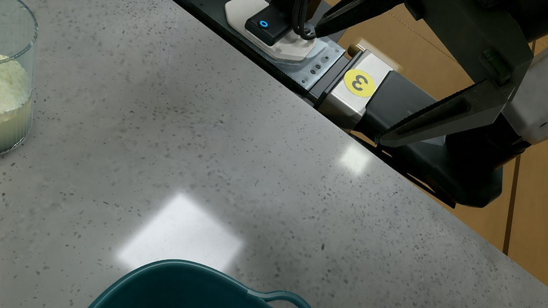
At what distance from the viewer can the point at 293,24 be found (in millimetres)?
605

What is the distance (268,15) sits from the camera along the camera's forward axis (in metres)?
0.609

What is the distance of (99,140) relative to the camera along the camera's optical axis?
384 mm

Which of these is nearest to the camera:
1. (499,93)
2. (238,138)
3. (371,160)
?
(499,93)

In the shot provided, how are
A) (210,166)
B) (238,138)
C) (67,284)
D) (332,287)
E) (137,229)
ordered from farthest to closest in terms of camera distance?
(238,138) → (210,166) → (332,287) → (137,229) → (67,284)

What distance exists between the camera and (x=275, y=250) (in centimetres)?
39.0

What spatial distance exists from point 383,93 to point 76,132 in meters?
0.406

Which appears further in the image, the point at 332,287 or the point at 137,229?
the point at 332,287

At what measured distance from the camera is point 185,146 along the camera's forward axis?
418 mm

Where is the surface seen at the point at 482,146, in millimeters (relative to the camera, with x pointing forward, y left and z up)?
(538, -266, 9)

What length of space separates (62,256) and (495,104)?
0.311m

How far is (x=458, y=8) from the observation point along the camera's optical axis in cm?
25.6

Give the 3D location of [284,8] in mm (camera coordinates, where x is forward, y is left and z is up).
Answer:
(631, -16, 218)

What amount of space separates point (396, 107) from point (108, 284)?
17.22 inches

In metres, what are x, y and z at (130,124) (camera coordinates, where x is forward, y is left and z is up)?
(0.407, 0.138, 0.028)

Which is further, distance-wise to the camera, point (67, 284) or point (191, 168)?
point (191, 168)

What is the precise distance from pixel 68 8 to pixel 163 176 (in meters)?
0.230

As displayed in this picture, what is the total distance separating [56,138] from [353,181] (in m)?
0.305

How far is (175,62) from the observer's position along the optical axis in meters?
0.480

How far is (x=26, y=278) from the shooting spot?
298 millimetres

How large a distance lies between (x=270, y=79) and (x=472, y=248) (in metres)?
0.314

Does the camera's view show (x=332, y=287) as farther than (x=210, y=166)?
No

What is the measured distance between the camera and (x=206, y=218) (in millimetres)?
381
